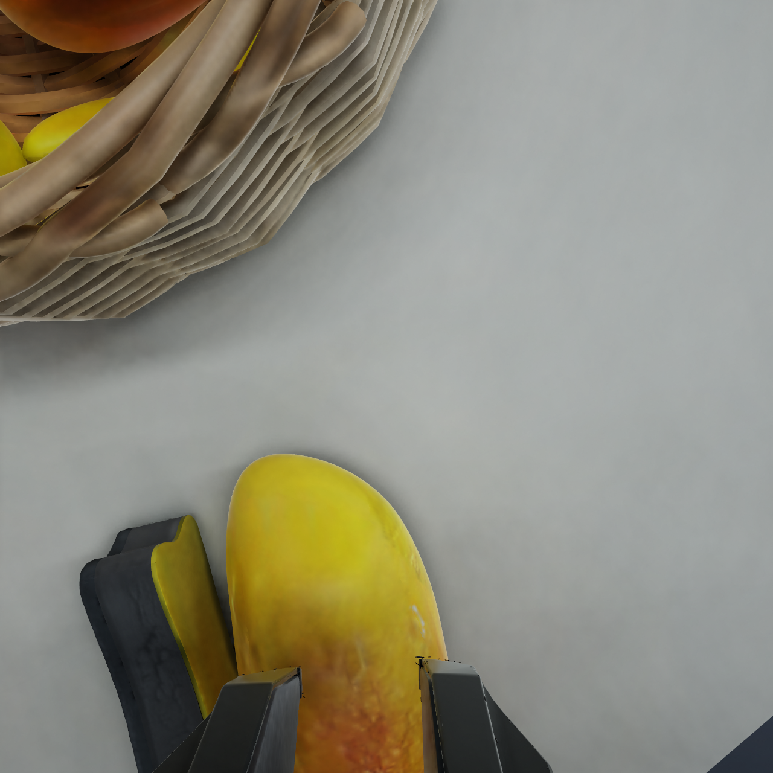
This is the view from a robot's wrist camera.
When pixel (364, 408) and pixel (2, 755) are compared by distance to the fingertips, the closer is pixel (364, 408).
The sideways correction needed to align the end effector with pixel (31, 41) is 8.2 centimetres left.
The approach depth from the fingertips to pixel (31, 41) is about 5.1 centimetres.
From the wrist cam's viewpoint, getting the tool on pixel (31, 41) means going up.
